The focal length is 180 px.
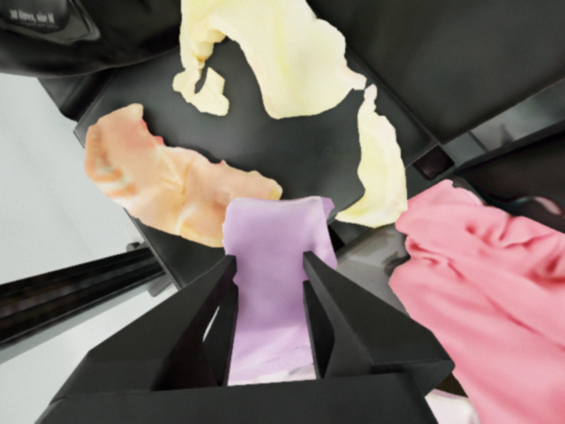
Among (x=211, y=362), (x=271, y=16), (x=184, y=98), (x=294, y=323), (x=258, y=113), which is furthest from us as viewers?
(x=184, y=98)

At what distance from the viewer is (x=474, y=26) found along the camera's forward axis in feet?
0.529

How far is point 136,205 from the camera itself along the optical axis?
1.051 feet

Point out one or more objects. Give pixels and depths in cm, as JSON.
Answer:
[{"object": "pale yellow towel", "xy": [298, 41], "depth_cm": 23.0}, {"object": "orange towel", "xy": [171, 183], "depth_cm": 30.4}]

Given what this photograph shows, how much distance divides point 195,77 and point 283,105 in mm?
167

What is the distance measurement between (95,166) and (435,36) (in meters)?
0.502

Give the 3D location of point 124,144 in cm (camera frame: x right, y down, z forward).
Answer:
(-29.1, -12.5, 33.2)

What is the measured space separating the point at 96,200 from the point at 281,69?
1.221 m

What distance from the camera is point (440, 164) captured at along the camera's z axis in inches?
10.63

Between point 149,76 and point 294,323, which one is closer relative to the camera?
point 294,323

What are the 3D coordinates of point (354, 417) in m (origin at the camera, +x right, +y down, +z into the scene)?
(0.012, 0.035, 0.031)

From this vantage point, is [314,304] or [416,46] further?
[416,46]

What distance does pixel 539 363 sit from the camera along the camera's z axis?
0.548ft

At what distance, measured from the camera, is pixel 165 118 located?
0.325 m

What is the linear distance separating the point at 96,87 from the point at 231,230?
21.82 inches

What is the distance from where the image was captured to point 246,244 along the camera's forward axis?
91 mm

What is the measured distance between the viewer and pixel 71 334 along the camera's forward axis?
1054 mm

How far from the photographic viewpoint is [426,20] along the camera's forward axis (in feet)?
0.595
